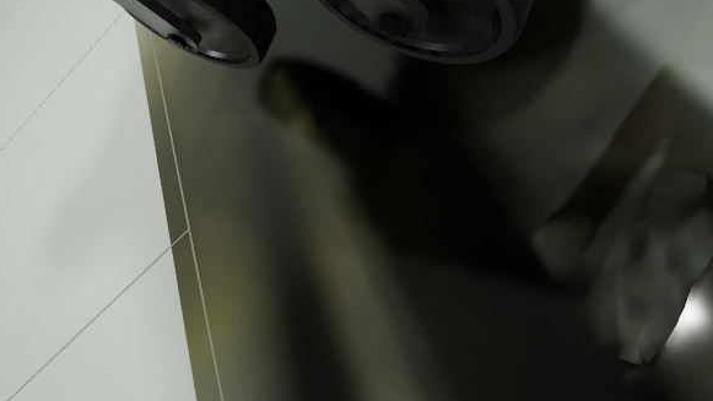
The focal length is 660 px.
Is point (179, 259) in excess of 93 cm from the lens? No.
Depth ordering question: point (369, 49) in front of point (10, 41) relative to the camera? Yes.
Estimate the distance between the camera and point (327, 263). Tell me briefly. Maybe 58.0 cm.
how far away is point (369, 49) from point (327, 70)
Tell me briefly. approx 5.7 cm
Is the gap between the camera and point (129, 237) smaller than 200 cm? Yes.
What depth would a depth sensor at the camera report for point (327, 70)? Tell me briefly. Somewhere near 70.3 cm.
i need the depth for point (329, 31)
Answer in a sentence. That's 73.2 cm.
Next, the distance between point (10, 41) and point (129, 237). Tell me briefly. Best guess: 100.9 cm.
